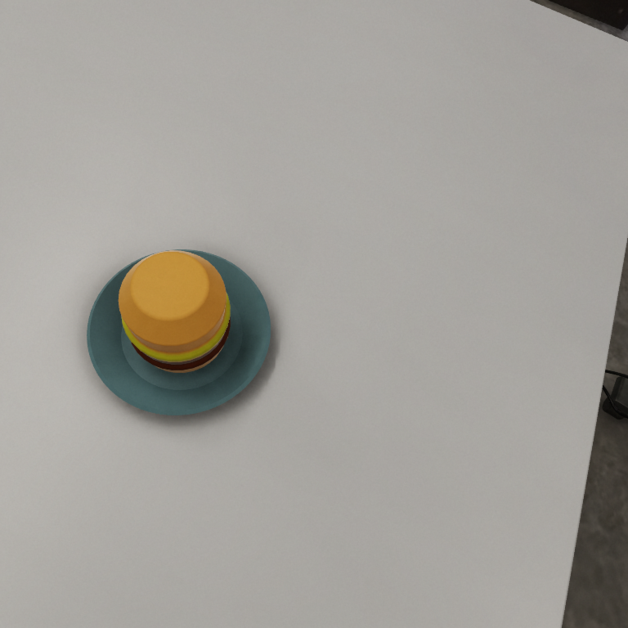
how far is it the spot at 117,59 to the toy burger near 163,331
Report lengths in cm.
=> 24.2 centimetres
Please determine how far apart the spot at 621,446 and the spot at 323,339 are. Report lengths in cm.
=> 114.8 centimetres
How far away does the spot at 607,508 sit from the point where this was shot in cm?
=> 110.2 centimetres
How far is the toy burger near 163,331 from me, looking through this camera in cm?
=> 22.6 centimetres
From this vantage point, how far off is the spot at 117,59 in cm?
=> 36.0 centimetres
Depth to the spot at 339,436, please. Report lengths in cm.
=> 27.9 centimetres
